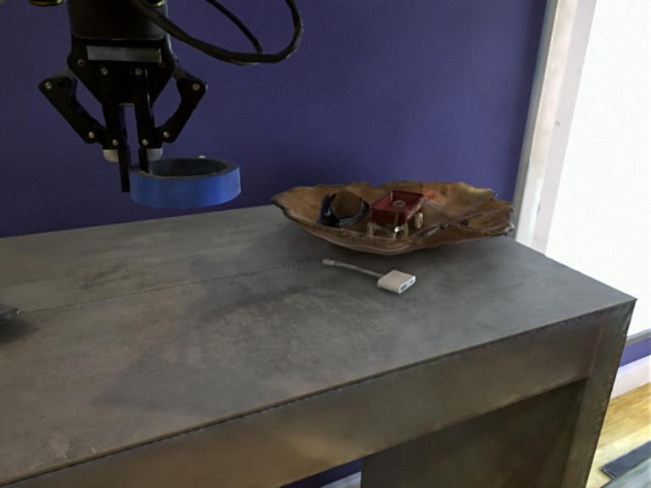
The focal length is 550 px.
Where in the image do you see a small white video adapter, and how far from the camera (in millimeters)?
[399, 280], 585 millimeters

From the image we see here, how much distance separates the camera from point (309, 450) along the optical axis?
442mm

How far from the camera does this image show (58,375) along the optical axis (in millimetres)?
430

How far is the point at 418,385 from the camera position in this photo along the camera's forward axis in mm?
472

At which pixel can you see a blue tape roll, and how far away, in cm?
(197, 184), 44.6 cm

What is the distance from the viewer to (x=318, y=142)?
2.898 ft

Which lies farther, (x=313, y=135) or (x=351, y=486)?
(x=351, y=486)

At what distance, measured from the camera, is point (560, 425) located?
2.101 feet

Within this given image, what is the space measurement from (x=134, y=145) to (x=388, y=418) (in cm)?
50.9

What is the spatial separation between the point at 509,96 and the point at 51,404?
0.940 m

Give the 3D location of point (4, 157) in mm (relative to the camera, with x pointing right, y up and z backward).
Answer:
(-400, 108, -680)

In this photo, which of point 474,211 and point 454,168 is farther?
point 454,168

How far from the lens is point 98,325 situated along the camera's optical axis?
50.1 cm

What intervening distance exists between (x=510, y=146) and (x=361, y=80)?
1.262 ft

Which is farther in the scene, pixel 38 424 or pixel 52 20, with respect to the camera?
pixel 52 20

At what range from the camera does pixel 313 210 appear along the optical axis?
0.746 meters

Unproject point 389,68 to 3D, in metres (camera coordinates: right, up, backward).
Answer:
(0.105, 0.289, -0.898)

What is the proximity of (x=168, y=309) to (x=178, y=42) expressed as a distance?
1.279 feet

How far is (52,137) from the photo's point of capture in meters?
0.698
